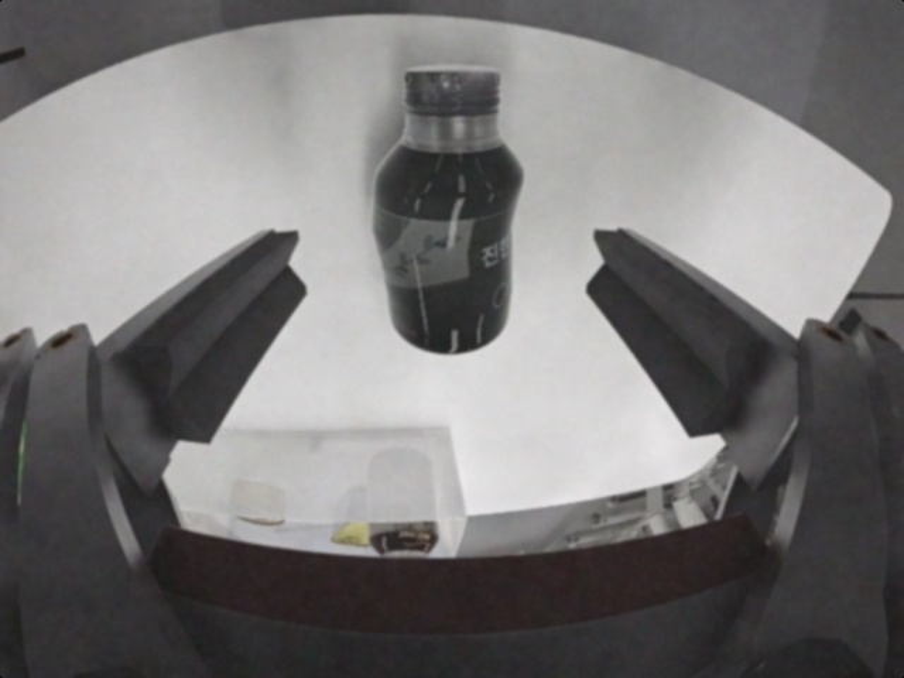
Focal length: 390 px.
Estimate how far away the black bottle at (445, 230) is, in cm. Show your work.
Real size: about 6.0 cm
Opposite edges: (371, 230), (512, 230)
Size in the image = 512 - 371 = 141 px
Depth = focal length * real size / size in the image = 390 * 6.0 / 141 = 16.6 cm
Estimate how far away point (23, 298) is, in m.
0.19
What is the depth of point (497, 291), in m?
0.17
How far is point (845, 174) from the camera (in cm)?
18.8
